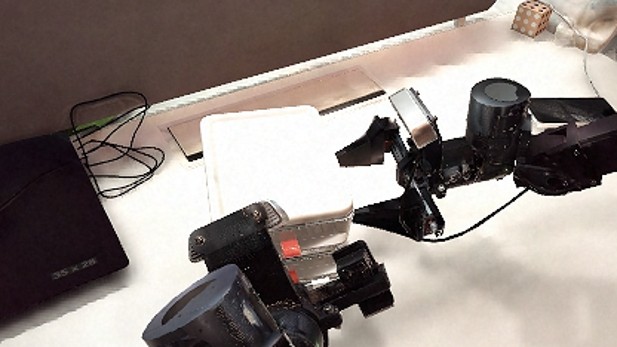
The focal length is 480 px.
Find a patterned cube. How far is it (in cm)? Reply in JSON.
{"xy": [527, 15], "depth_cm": 106.3}
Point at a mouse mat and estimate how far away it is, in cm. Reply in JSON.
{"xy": [68, 221], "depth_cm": 59.7}
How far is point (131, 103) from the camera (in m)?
0.753
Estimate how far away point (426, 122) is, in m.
0.467
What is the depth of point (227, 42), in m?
0.784
